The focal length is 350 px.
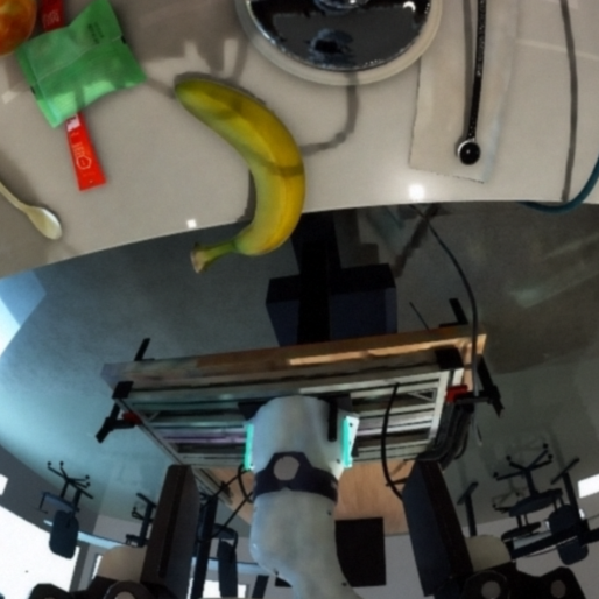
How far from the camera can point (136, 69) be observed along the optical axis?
0.740ft

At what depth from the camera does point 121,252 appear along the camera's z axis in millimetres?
1347

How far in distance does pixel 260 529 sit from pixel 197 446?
0.349m

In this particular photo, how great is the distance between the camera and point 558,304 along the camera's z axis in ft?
4.653

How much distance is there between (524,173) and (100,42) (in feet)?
1.279

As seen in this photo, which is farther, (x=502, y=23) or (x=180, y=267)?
(x=180, y=267)

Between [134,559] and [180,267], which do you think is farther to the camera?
[180,267]

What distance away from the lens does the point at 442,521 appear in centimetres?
7.0

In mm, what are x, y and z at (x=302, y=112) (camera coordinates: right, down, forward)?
(4, -154, 257)

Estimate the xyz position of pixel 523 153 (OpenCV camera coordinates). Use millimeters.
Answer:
(209, -139, 259)

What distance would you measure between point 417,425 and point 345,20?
55.7 cm

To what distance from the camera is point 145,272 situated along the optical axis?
1.411 metres

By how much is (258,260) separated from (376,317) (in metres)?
0.520

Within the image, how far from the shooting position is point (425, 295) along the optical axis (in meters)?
1.435

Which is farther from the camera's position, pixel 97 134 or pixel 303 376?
pixel 303 376

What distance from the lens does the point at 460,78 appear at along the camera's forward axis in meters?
0.225

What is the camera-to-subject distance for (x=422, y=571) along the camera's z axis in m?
0.071
